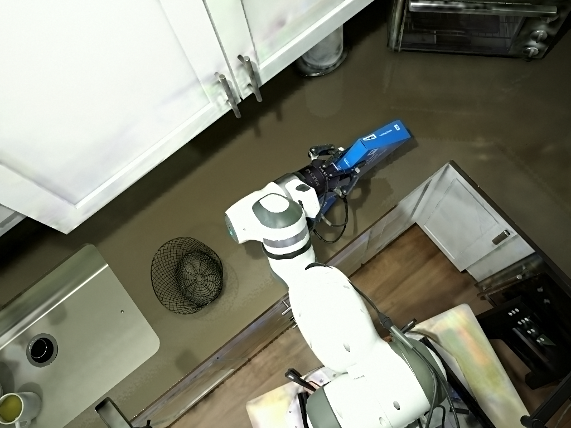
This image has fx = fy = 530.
- greater camera distance (the point at <272, 230>, the paper towel holder at <303, 67>): the paper towel holder at <303, 67>
- the blue box at <380, 144> range from camera: 1.2 meters
- spatial distance the mug at <21, 402> to the black basket at <211, 259>: 0.7 meters
- farther item, the point at <284, 368> vs the point at <374, 229>: the point at <284, 368>
- range the point at <272, 230> to the point at <221, 170>: 0.6 meters
- depth reading for the mug at <21, 402>: 1.6 meters
